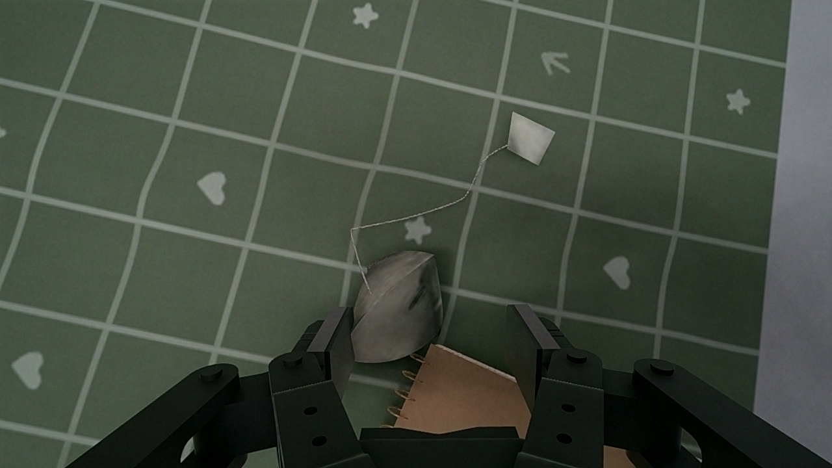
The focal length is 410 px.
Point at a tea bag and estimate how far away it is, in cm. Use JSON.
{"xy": [402, 300], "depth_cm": 15.3}
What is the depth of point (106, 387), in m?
0.17
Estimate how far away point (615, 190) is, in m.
0.19
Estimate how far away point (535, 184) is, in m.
0.19
